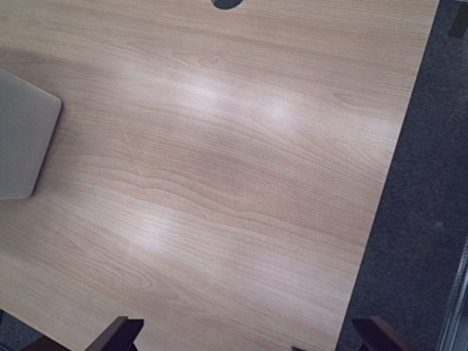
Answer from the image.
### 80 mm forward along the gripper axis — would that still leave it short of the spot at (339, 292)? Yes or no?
Yes

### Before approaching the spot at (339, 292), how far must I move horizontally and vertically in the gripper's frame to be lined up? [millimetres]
Right 107 mm, down 46 mm

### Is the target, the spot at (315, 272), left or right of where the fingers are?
Right

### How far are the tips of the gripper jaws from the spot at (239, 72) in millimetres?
264 mm

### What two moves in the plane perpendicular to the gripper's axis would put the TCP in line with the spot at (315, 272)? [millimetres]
Right 83 mm, down 27 mm

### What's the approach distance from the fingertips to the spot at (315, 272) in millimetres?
125 mm

